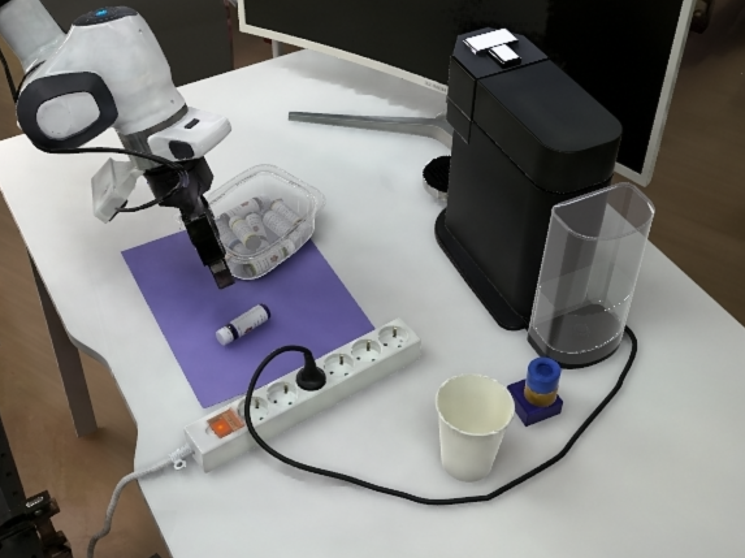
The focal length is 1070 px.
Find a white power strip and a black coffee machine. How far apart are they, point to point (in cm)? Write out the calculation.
White power strip: at (291, 407), depth ≈ 129.0 cm
Black coffee machine: at (514, 154), depth ≈ 129.1 cm
Gap across the image ≈ 40.7 cm
Depth gap = 129.1 - 129.0 = 0.1 cm
Total distance = sqrt(gap across the image^2 + depth gap^2) = sqrt(40.7^2 + 0.1^2) = 40.7 cm
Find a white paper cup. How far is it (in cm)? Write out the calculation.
Pixel: (470, 431)
Edge pixels: (471, 373), (483, 478)
Span in pixels = sqrt((483 - 471)^2 + (478 - 373)^2) = 106 px
Real span ≈ 12.7 cm
Distance = focal length * real span / span in pixels = 1070 * 12.7 / 106 = 128.2 cm
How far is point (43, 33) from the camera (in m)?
1.262
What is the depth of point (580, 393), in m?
1.339
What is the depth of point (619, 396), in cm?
133.4
